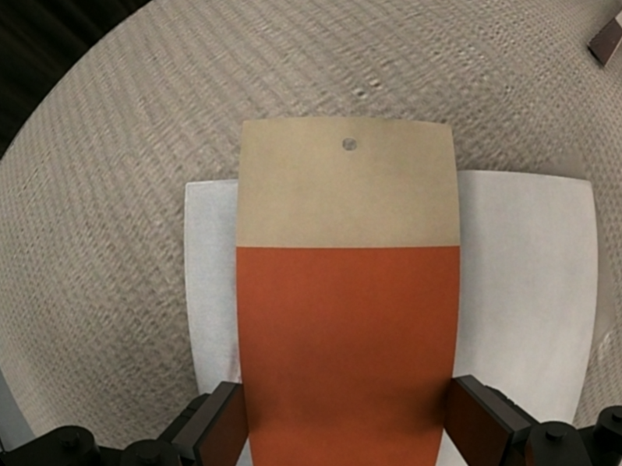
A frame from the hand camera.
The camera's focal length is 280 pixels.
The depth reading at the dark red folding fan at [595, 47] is 12.3cm.
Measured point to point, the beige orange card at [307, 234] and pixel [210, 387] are 11.3cm apart.
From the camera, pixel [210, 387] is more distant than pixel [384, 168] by 5.3cm.
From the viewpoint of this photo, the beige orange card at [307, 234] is 7.9cm away.
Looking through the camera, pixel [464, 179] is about 12.0cm away.
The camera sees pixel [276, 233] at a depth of 8.0cm.
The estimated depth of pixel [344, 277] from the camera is 7.8cm.
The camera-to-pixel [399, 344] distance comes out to 7.6cm.
